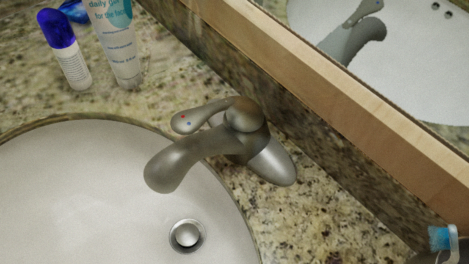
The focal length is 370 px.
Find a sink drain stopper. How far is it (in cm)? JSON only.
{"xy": [192, 233], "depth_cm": 56.1}
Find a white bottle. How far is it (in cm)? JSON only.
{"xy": [83, 79], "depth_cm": 50.7}
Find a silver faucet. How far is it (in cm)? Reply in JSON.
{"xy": [209, 142], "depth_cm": 39.4}
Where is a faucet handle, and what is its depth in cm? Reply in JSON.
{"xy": [248, 113], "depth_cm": 39.3}
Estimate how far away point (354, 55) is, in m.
0.34
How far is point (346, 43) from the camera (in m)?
0.34
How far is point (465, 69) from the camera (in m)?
0.27
